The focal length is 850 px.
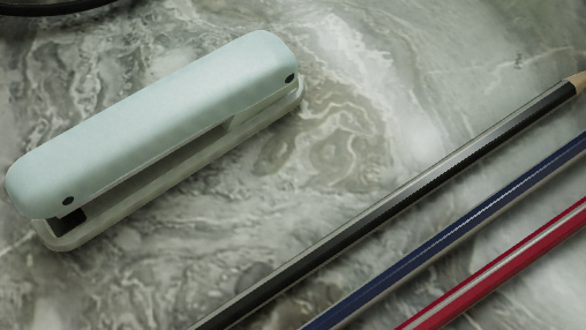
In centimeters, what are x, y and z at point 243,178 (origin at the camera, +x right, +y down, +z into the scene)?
(-1.7, 0.5, 29.4)

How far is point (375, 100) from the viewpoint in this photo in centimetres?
30.5

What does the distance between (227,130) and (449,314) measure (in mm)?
98

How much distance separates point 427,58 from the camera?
312mm

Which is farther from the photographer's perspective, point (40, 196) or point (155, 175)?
point (155, 175)

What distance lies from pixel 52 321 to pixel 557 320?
0.160 m

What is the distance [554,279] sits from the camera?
0.268 meters

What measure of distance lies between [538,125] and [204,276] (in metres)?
0.126

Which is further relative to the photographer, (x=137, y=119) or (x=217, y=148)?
(x=217, y=148)

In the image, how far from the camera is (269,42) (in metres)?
0.287

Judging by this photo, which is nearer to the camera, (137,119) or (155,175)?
(137,119)

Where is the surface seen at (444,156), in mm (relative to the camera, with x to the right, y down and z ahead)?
(52, -3, 292)

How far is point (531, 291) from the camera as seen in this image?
0.267m

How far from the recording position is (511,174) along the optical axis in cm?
28.7

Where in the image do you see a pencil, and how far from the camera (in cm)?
(577, 222), 26.9 cm

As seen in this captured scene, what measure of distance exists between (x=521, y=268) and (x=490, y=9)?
0.106 metres

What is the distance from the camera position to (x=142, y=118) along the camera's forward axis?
0.268 m

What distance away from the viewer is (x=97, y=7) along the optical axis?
32.8cm
